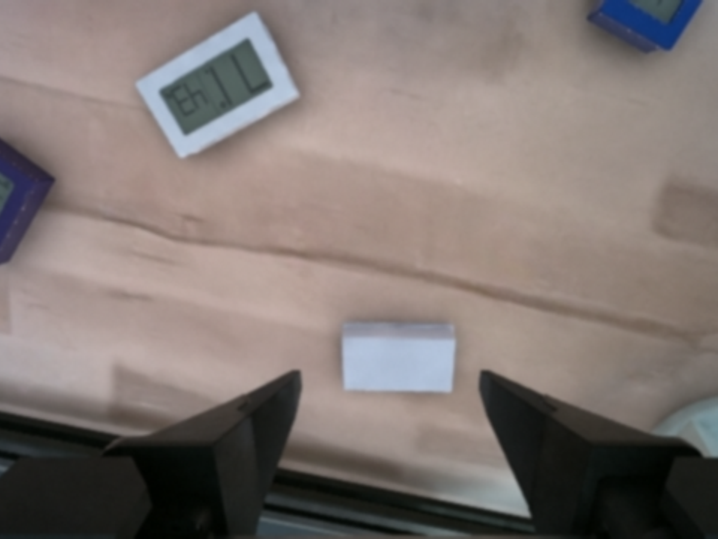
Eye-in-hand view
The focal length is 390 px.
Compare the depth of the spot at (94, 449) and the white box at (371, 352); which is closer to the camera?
white box at (371, 352)

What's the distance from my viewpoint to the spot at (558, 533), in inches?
4.2

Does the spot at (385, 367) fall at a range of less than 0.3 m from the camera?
yep

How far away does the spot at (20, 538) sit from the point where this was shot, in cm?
7.5

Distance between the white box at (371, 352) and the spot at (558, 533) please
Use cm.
10.4

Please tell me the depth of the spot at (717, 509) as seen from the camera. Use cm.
7.4

